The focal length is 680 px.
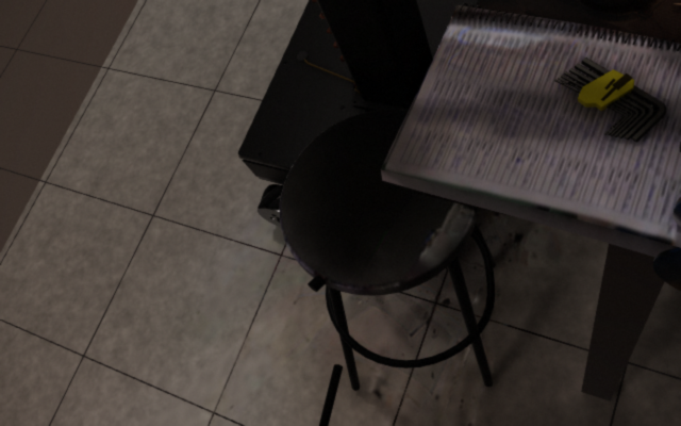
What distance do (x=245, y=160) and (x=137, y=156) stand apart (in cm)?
57.2

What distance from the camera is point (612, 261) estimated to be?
2.324ft

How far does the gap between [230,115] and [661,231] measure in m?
1.629

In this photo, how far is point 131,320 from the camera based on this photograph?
1861 millimetres

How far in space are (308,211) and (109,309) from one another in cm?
106.1

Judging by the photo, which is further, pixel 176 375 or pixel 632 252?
pixel 176 375

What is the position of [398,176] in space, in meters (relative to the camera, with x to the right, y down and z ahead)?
(0.057, -0.036, 0.664)

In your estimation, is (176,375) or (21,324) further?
(21,324)

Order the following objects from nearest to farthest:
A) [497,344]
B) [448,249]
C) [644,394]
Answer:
[448,249] < [644,394] < [497,344]

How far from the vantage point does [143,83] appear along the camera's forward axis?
86.61 inches

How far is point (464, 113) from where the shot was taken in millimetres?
672

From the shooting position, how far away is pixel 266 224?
1.859 metres

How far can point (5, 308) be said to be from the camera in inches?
78.70

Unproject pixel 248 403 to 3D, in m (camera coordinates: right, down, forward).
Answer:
(-0.227, 0.468, 1.672)

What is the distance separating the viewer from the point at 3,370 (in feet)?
6.284

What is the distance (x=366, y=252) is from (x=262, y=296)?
2.704 feet

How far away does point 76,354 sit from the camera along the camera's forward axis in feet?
6.130
